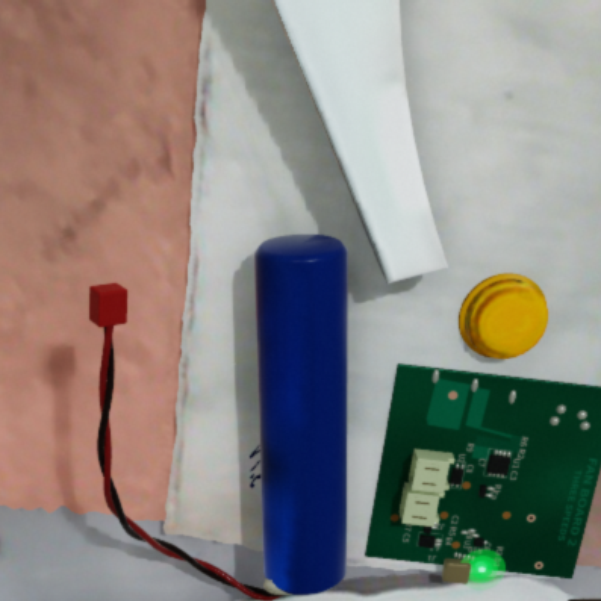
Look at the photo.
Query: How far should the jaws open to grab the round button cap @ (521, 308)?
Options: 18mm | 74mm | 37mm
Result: 18mm
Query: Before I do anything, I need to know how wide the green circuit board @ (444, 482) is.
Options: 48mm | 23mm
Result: 48mm
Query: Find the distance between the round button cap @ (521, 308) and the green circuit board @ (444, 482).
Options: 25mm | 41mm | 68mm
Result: 41mm
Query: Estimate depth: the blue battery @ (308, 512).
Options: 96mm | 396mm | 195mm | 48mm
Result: 195mm
